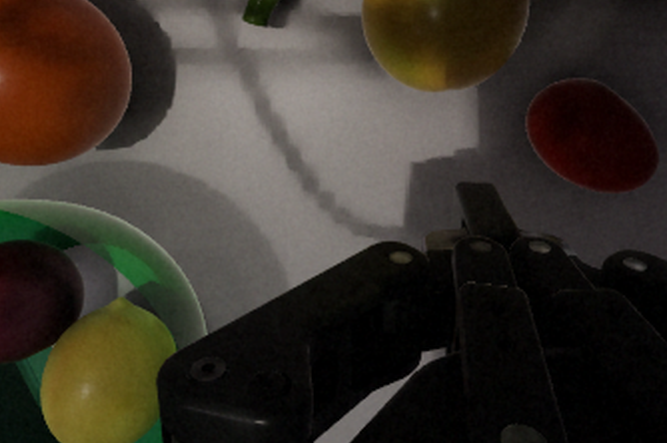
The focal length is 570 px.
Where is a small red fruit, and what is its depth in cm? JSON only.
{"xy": [566, 120], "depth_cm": 21.2}
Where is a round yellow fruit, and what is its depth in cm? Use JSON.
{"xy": [440, 36], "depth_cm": 18.9}
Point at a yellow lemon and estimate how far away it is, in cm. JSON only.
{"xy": [114, 368], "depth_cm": 22.3}
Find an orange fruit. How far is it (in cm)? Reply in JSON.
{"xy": [72, 76], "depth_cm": 19.6}
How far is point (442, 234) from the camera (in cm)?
13.9
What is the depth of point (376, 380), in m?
0.116
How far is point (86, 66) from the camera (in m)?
0.199
